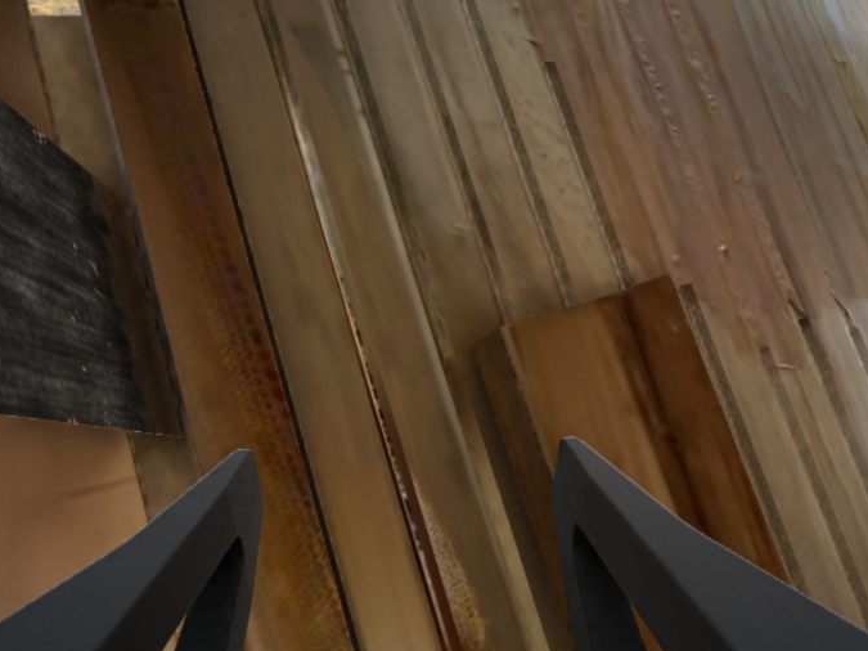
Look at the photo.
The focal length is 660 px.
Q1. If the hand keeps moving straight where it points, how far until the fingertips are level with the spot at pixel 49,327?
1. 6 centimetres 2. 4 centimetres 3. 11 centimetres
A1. 1. 6 centimetres

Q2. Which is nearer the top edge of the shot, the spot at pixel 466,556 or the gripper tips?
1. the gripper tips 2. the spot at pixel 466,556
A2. 1. the gripper tips

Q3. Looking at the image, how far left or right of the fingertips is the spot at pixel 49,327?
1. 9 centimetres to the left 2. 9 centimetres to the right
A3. 1. 9 centimetres to the left

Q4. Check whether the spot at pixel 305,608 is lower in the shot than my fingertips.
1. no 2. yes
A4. 2. yes

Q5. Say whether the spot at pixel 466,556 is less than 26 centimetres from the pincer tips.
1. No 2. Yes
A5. 2. Yes

